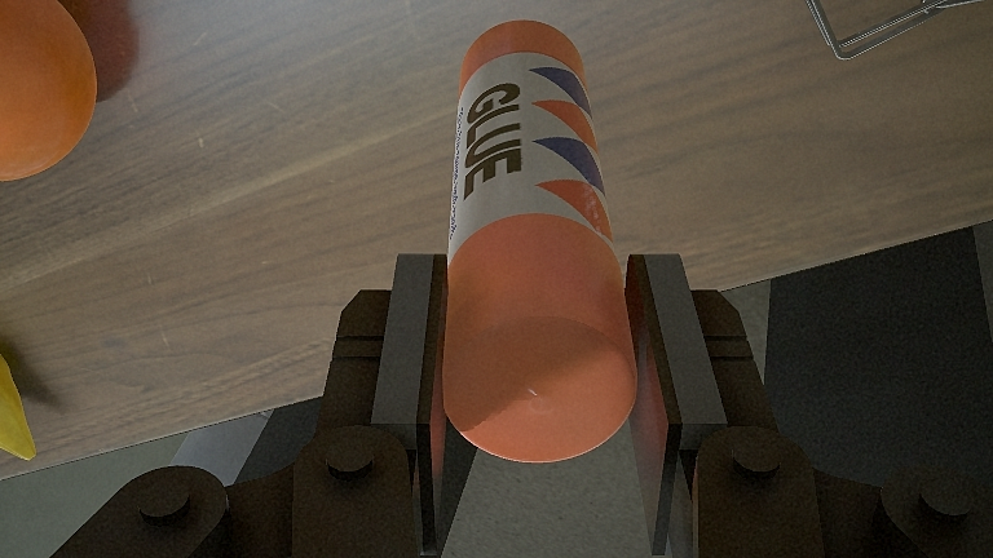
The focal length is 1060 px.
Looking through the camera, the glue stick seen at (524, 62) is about 7.9 inches away.
